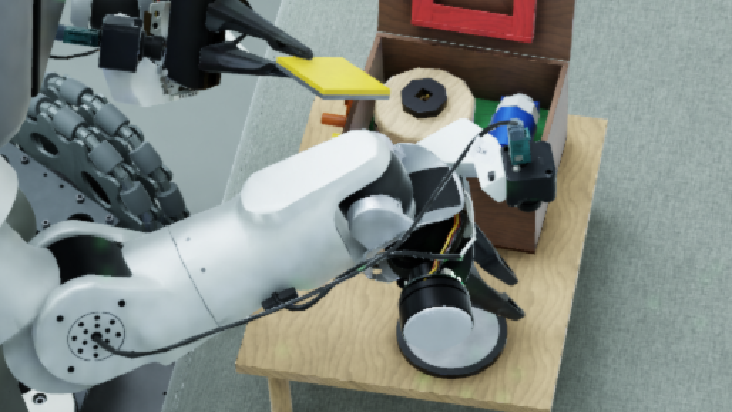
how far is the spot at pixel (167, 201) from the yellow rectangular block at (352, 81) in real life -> Approx. 0.54 m
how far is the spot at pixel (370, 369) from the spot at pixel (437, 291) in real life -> Approx. 0.14 m
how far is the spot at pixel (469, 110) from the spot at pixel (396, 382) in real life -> Approx. 0.20 m
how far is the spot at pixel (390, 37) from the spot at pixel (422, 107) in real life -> Approx. 0.06 m
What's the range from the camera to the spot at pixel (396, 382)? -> Approx. 1.63 m
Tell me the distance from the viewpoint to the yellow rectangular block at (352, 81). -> Approx. 1.62 m
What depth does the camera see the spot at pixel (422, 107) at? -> Approx. 1.69 m
